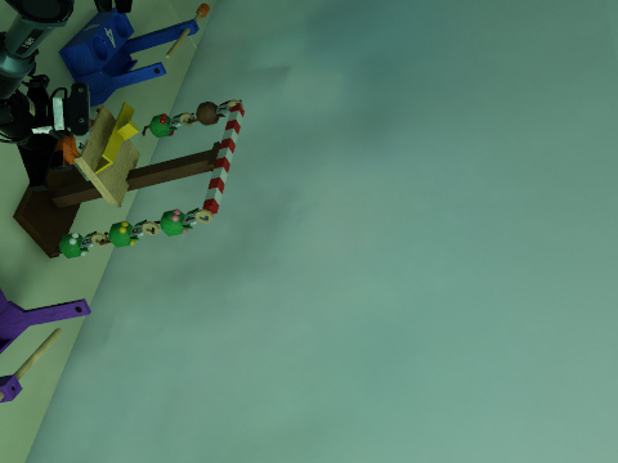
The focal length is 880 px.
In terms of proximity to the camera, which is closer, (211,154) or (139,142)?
(211,154)

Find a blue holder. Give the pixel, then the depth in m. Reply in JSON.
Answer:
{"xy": [99, 39], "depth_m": 1.595}

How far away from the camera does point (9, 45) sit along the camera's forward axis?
1001 millimetres

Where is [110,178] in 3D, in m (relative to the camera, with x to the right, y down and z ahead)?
(-0.302, -0.081, 1.340)

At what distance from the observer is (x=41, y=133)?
1193mm

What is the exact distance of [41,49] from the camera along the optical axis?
4.965 ft

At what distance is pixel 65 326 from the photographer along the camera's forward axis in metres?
1.430

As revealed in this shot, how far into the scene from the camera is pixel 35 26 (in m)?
0.957

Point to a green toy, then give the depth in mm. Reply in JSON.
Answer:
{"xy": [128, 232], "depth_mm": 1285}

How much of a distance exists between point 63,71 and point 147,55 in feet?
1.018

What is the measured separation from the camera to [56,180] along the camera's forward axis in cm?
145.0

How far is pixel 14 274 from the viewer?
134.4 centimetres

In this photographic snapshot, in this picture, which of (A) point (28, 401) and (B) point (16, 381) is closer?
(B) point (16, 381)

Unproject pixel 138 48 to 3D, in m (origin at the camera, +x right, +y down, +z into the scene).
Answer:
(-0.333, -0.358, 1.722)

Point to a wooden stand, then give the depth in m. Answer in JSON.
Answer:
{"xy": [37, 210], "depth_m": 1.394}

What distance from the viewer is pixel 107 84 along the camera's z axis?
61.96 inches

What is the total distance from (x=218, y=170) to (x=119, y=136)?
15.8 centimetres

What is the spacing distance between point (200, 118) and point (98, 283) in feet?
1.152

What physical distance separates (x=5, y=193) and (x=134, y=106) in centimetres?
45.7

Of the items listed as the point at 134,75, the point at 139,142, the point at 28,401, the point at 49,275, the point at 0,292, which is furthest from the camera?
the point at 139,142
